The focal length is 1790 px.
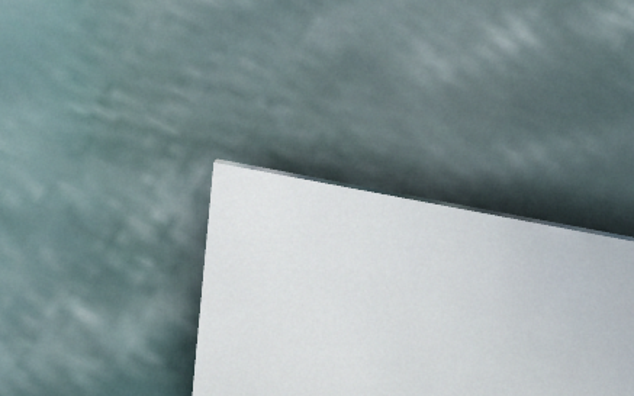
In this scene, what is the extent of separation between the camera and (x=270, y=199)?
13.4 centimetres

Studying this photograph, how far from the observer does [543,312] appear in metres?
0.13

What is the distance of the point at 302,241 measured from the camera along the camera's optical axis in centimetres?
13.5

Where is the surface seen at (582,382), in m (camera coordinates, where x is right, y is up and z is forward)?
(0.020, -0.014, 0.134)

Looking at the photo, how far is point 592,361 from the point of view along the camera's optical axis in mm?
134

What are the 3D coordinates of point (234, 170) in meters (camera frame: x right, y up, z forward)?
(-0.006, 0.002, 0.134)

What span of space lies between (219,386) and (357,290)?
13 mm

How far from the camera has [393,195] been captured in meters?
0.13

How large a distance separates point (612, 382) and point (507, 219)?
0.01 metres

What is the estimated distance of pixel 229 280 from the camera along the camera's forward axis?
136 millimetres

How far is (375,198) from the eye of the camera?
133 millimetres

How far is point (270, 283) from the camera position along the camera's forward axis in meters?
0.14

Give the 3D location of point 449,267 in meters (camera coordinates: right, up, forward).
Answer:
(0.010, -0.005, 0.134)

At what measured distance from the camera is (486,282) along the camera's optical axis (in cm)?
13.4
